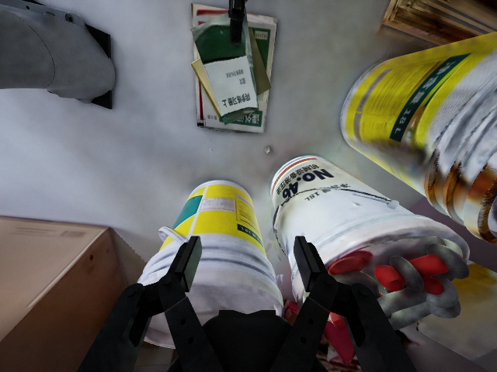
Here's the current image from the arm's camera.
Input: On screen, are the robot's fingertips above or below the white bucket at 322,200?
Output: below
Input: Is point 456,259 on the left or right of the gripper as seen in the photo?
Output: right
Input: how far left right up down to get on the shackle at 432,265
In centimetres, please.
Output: right 28.4 centimeters; down 10.6 centimeters
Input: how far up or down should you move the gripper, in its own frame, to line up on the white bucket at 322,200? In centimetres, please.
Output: down 6.4 centimeters
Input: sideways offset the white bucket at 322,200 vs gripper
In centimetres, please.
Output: right 16.0 centimeters
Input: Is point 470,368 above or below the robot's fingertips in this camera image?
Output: below
